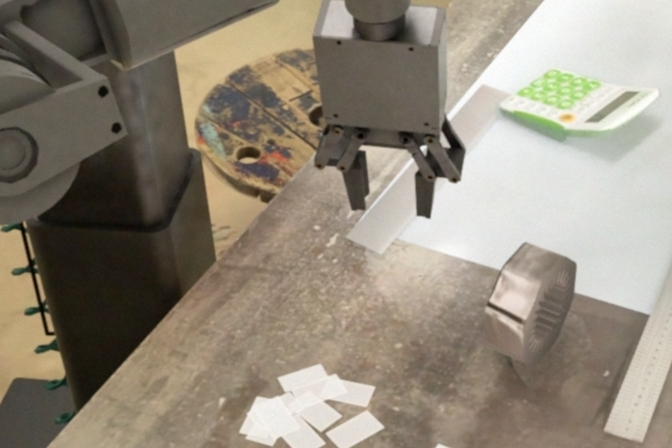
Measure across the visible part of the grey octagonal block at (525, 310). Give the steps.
True size: about 9.5 cm
Endpoints: (508, 355), (550, 250)
Size in pixels = sqrt((550 - 508)^2 + (355 - 250)^2) = 113 px
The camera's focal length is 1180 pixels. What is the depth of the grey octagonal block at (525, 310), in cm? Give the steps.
Depth = focal length * true size / size in pixels = 1180 * 9.5 / 113 = 99.2 cm
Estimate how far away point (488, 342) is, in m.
0.997
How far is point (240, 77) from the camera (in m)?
1.860
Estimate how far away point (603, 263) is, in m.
1.127
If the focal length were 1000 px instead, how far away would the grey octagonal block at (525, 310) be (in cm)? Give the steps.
Depth = focal length * true size / size in pixels = 1000 * 9.5 / 113 = 84.1 cm
